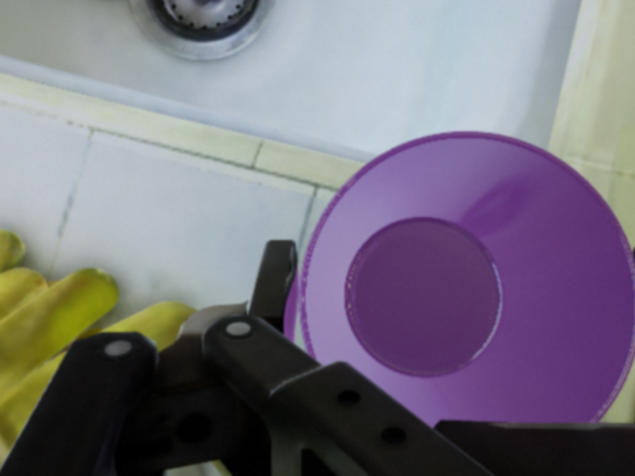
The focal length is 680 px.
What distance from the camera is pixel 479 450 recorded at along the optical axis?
0.09m

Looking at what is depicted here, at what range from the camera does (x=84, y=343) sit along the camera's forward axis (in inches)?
4.30

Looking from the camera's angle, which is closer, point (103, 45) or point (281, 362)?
point (281, 362)

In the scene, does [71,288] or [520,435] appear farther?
[71,288]

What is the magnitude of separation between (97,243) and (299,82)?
24.6 cm

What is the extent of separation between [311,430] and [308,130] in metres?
0.44

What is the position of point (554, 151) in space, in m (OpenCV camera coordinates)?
(0.116, -0.043, 0.330)

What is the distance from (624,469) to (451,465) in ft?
0.09

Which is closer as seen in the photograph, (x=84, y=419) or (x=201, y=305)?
(x=84, y=419)

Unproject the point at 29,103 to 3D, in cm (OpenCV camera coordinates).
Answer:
(-13.7, -6.4, 32.7)

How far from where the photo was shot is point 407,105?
1.677 ft

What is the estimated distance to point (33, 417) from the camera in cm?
9.2

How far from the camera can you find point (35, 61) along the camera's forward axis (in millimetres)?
513

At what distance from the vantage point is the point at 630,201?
0.31m

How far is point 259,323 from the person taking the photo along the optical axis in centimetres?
11.4

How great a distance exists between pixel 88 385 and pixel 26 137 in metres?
0.26

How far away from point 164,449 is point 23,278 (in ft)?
0.71

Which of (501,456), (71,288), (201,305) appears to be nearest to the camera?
(501,456)

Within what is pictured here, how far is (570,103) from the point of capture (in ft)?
1.06

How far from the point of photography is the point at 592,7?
1.074 ft

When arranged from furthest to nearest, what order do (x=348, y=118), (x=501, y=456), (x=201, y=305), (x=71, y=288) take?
1. (x=348, y=118)
2. (x=201, y=305)
3. (x=71, y=288)
4. (x=501, y=456)

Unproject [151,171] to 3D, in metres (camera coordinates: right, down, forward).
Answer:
(-0.078, -0.031, 0.322)

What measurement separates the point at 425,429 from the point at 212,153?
0.835 feet
